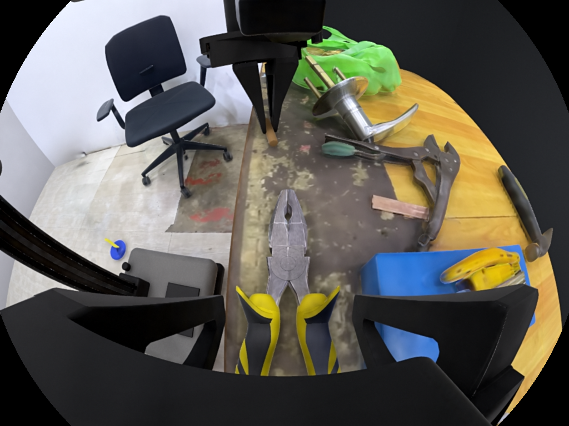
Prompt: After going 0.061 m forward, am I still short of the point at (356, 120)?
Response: Yes.

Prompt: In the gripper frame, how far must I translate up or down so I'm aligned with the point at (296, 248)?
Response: Up by 0.023 m.

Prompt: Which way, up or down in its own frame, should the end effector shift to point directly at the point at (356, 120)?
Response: Up.

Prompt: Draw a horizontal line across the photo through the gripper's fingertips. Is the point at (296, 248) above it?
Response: Yes.

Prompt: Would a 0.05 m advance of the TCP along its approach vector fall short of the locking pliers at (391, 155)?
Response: Yes.

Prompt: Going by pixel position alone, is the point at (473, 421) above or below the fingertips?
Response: Below.

